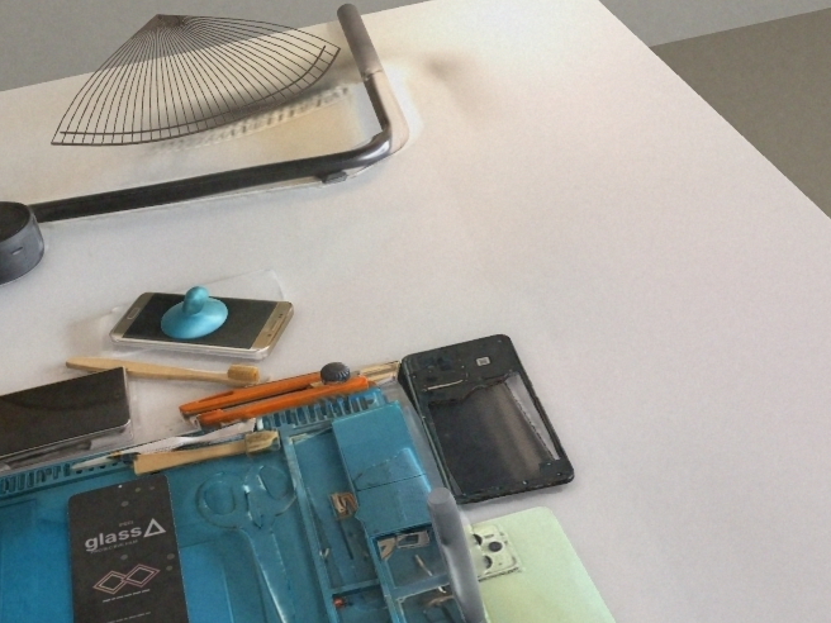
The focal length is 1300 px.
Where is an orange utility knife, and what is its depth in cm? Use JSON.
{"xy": [305, 388], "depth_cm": 96.0}
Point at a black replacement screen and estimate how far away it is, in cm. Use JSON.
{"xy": [113, 595], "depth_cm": 81.9}
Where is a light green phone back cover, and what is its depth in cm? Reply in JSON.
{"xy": [542, 595], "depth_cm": 76.6}
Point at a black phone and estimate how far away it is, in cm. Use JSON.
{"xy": [103, 423], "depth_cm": 95.4}
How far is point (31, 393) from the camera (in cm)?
100.0
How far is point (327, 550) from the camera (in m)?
0.82
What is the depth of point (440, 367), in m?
0.96
